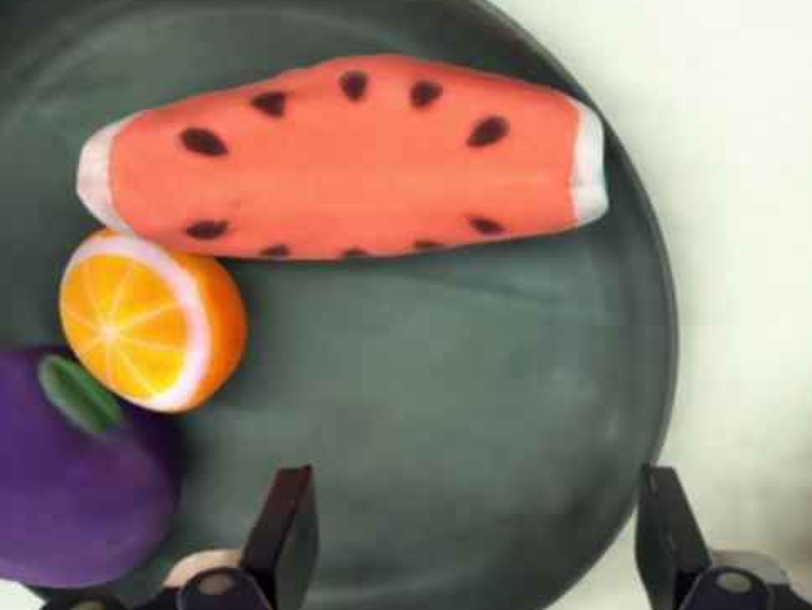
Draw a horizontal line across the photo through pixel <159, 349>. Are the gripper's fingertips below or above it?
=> In the photo, the gripper's fingertips are below pixel <159, 349>.
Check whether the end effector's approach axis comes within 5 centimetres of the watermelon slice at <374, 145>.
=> No
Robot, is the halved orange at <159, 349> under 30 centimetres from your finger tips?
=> Yes
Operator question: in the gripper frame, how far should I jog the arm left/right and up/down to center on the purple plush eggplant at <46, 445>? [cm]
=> It's 12.5 centimetres left and 2.1 centimetres down.
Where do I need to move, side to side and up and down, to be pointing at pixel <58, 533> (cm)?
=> You'd go 12.0 centimetres left and 4.3 centimetres down.
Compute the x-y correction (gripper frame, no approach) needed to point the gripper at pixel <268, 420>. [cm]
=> The gripper should go 7.4 centimetres left and 3.8 centimetres down.
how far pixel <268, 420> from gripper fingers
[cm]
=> About 14.0 centimetres from pixel <268, 420>.
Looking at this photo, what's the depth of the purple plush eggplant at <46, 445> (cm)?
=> It's roughly 25.5 centimetres from the lens.
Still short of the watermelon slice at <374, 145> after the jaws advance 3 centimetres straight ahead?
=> Yes
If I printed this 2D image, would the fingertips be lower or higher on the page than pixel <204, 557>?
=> The fingertips are higher in the 2D image.
